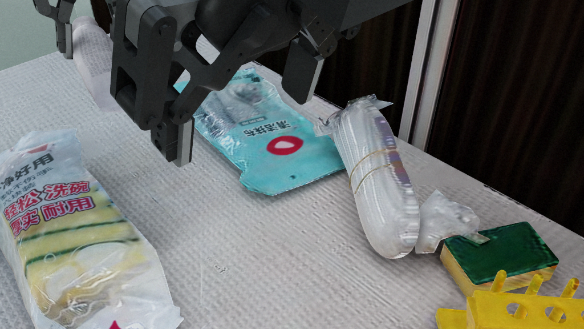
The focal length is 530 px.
The front-to-back separation from the spot at column 311, row 93 back to the spot at column 193, row 301 is 18 cm.
The front-to-back separation from the spot at column 295, row 84 back to the spot at column 258, row 232 is 25 cm.
The front-to-back separation from the spot at column 325, row 296 back to the spot at column 575, row 16 is 9 cm.
The distance from the camera to the spot at column 46, row 282 comes out to 45 cm.
The vector from the spot at column 575, row 16 to the spot at column 46, row 282 has a length of 62 cm.
The spot at column 193, row 301 lies at a distance from the spot at column 295, row 84 of about 28 cm.
